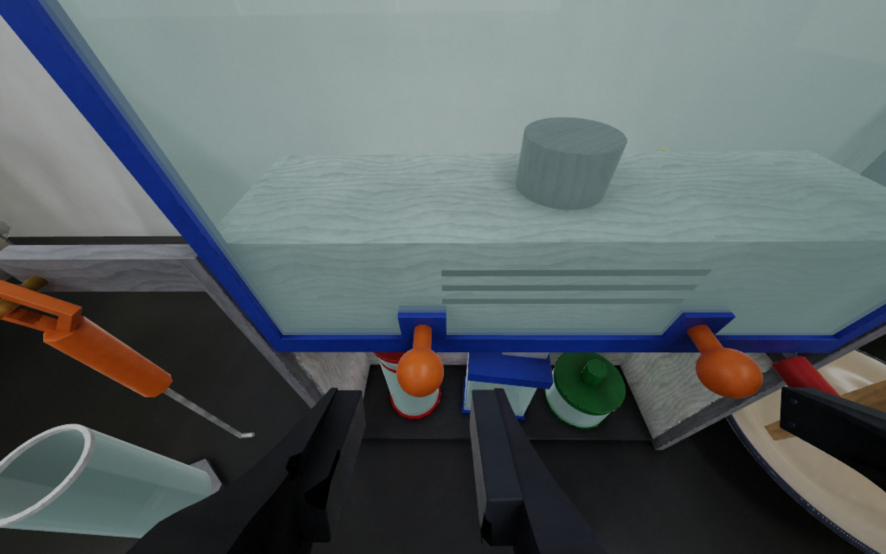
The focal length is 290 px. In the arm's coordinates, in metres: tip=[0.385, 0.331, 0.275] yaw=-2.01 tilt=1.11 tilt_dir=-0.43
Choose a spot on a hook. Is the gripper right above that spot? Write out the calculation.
Hook: at (86, 346)
Spot straight below the gripper: (435, 493)
Offset right in the picture ~ -0.156 m
Offset up in the picture ~ 0.025 m
Picture right, in the arm's axes = (cos(yaw), sin(yaw)) = (cos(-2.01), sin(-2.01)) = (-0.425, -0.905)
Picture up, in the arm's axes = (-sin(yaw), cos(yaw)) = (0.905, -0.425)
Move = offset right * picture right + offset up * picture up = -0.156 * (-0.425, -0.905) + 0.025 * (0.905, -0.425) = (0.089, 0.131) m
New position = tip + move = (0.385, 0.331) + (0.089, 0.131) = (0.474, 0.462) m
Distance to move = sqrt(0.089**2 + 0.131**2) = 0.158 m
Lined up (within 0.02 m)? 0.158 >= 0.02, so no
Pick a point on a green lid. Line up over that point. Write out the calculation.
Green lid: at (597, 388)
Spot straight below the gripper: (435, 493)
Offset right in the picture ~ 0.163 m
Offset up in the picture ~ 0.077 m
Picture right, in the arm's axes = (cos(yaw), sin(yaw)) = (cos(-2.01), sin(-2.01)) = (-0.425, -0.905)
Picture up, in the arm's axes = (-sin(yaw), cos(yaw)) = (0.905, -0.425)
Move = offset right * picture right + offset up * picture up = 0.163 * (-0.425, -0.905) + 0.077 * (0.905, -0.425) = (0.000, -0.180) m
New position = tip + move = (0.385, 0.331) + (0.000, -0.180) = (0.385, 0.151) m
Distance to move = sqrt(0.000**2 + (-0.180)**2) = 0.180 m
Already lined up (within 0.02 m)? 0.180 >= 0.02, so no
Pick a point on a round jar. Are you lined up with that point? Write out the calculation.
Round jar: at (561, 410)
Spot straight below the gripper: (435, 493)
Offset right in the picture ~ 0.134 m
Offset up in the picture ~ 0.066 m
Picture right, in the arm's axes = (cos(yaw), sin(yaw)) = (cos(-2.01), sin(-2.01)) = (-0.425, -0.905)
Picture up, in the arm's axes = (-sin(yaw), cos(yaw)) = (0.905, -0.425)
Move = offset right * picture right + offset up * picture up = 0.134 * (-0.425, -0.905) + 0.066 * (0.905, -0.425) = (0.003, -0.149) m
New position = tip + move = (0.385, 0.331) + (0.003, -0.149) = (0.388, 0.182) m
Distance to move = sqrt(0.003**2 + (-0.149)**2) = 0.149 m
Lined up (within 0.02 m)? 0.149 >= 0.02, so no
